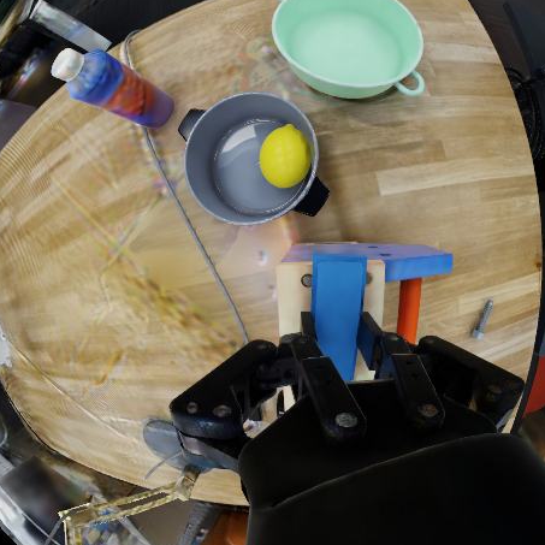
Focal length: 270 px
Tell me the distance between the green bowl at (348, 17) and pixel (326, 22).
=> 0.029 metres
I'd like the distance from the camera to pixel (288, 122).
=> 0.247 metres
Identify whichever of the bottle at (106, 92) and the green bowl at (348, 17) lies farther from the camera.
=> the green bowl
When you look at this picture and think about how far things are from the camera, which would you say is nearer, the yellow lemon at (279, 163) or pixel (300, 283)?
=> pixel (300, 283)
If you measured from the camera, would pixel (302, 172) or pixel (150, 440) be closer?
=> pixel (302, 172)
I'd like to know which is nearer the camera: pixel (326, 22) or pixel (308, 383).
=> pixel (308, 383)
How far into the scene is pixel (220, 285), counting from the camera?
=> 0.303 metres
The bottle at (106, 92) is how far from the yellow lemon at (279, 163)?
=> 0.177 metres
